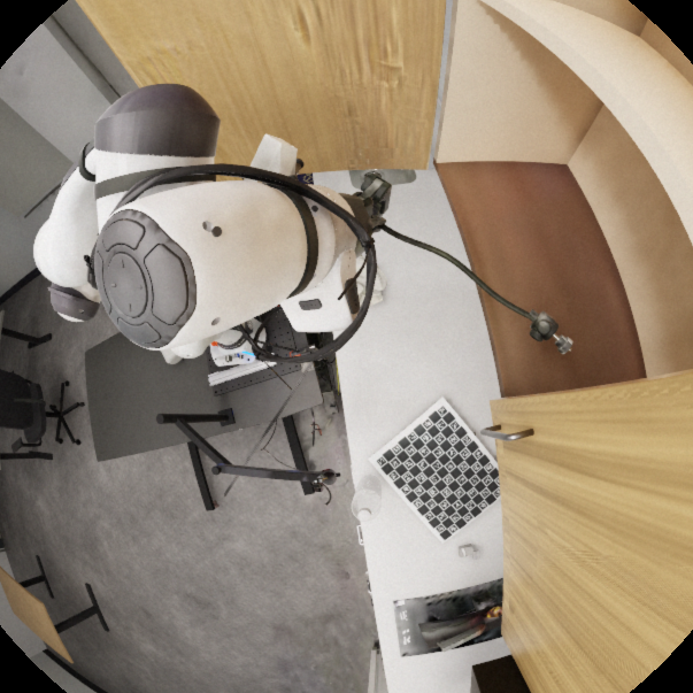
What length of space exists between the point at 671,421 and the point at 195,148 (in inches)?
13.15

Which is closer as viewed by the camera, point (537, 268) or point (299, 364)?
point (537, 268)

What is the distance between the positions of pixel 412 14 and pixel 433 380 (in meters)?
0.90

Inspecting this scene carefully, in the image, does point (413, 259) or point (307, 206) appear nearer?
point (307, 206)

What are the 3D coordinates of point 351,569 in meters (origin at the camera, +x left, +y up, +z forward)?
(-0.027, -1.405, 1.583)

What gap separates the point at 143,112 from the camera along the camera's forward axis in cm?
11.9

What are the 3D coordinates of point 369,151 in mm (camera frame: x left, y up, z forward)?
(-41, 356, 481)

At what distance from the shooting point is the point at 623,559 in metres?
0.12

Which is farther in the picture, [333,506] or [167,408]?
[333,506]

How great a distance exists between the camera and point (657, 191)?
0.850ft

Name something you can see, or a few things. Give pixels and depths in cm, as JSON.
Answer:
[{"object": "checkerboard calibration board", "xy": [413, 462], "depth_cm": 87.1}, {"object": "water bottle", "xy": [370, 494], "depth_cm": 66.5}]

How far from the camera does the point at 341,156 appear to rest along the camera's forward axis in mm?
499

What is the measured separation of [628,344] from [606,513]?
0.41 metres

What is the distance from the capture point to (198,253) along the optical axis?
4.37 inches

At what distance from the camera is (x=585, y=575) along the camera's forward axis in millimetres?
158

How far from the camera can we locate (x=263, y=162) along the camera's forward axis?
0.794 ft

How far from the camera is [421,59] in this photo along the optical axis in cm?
28.0

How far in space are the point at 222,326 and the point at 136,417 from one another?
51.67 inches
